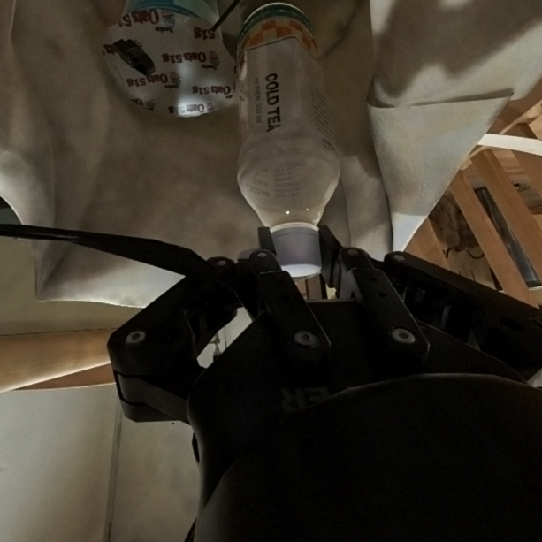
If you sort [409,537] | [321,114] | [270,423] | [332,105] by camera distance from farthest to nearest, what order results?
[332,105] → [321,114] → [270,423] → [409,537]

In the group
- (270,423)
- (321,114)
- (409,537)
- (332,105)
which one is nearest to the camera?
(409,537)

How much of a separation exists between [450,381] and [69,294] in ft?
0.50

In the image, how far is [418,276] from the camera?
11.6 cm

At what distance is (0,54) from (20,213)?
63 mm

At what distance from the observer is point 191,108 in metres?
0.22

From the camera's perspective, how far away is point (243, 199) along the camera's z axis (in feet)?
0.67

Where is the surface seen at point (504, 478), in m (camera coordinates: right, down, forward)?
(0.022, 0.019, 0.033)

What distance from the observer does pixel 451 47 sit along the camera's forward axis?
0.09 meters

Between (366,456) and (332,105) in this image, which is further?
(332,105)

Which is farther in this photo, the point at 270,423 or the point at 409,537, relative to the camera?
the point at 270,423

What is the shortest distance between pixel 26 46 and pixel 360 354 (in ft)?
0.61

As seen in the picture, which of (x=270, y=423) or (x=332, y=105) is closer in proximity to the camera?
(x=270, y=423)

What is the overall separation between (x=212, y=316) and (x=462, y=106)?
0.14 m

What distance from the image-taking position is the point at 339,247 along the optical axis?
0.456 ft

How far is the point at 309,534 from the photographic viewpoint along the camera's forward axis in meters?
0.04

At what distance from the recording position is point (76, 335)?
0.26 metres

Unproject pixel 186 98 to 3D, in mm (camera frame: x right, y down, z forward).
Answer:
(-74, -155, 206)

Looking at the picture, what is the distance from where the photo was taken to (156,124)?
0.23 meters

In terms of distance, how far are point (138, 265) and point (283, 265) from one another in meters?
0.08

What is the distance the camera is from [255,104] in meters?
0.15

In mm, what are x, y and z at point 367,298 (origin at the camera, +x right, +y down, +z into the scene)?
(29, 5, 91)

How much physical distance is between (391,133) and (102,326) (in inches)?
14.29
